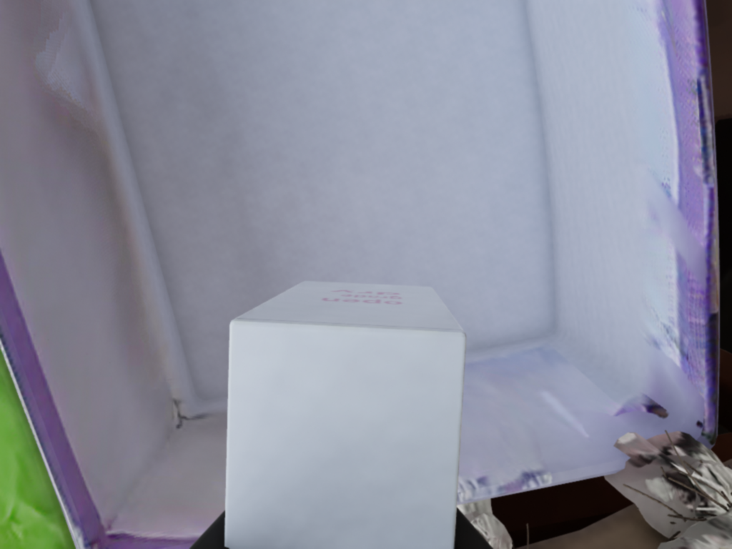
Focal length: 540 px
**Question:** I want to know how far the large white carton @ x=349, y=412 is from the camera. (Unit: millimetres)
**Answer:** 76

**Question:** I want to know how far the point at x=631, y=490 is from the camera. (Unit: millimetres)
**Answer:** 193

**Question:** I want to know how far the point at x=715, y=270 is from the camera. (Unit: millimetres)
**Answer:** 190

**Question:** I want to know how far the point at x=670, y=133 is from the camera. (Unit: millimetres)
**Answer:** 201

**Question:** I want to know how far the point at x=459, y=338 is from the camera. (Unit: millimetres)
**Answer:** 74

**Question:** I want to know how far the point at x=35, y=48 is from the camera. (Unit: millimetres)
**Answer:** 238

